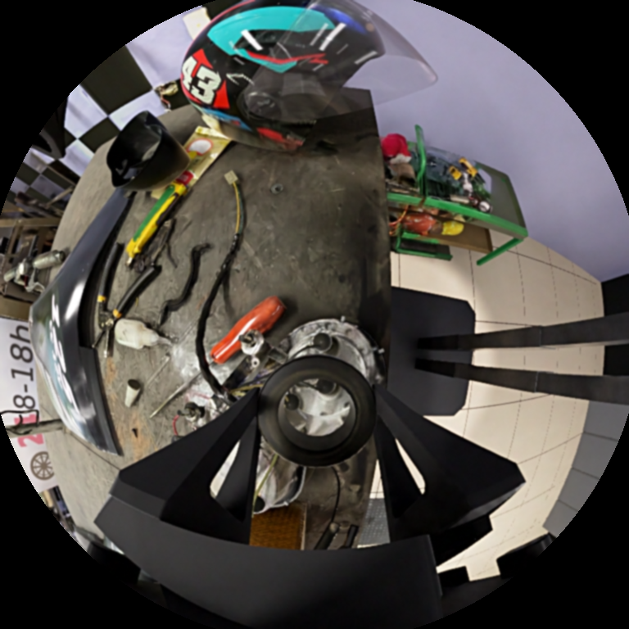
### Tell me the gap between the fingertips and the wire stripper pliers near 109,321. Tell me briefly.
I'd put it at 0.328 m.

### The yellow green utility knife near 133,245: offset from the fingertips, in the hand frame? Tell me briefly.
It's 0.259 m left, 0.070 m up and 0.184 m forward.

### how much to nudge the hand left or right for the black teal helmet near 268,83
Tell me briefly.
About 0.044 m left.

### In image space from the wrist cam, does the gripper go up or down toward the black teal helmet near 268,83? Tell me briefly.
The answer is up.

### Am I to the right of the black cable near 219,388, meaning I should slide left?
yes

